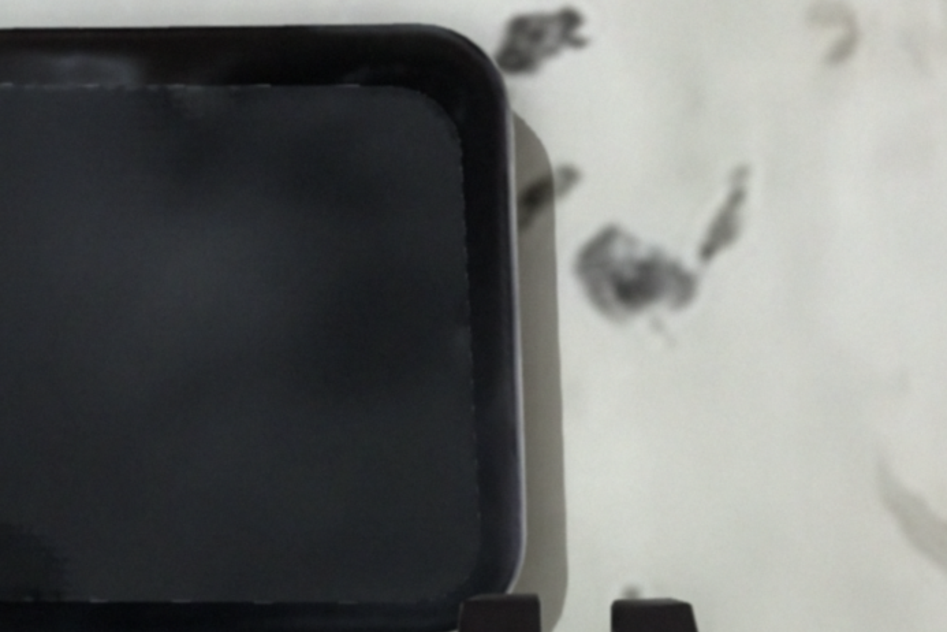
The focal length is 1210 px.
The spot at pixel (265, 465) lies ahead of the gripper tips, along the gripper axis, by 1.1 inches.
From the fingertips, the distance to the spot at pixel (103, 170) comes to 3.4 inches.
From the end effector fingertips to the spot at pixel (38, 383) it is 3.0 inches.
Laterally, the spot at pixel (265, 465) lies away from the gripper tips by 1.5 inches to the left.
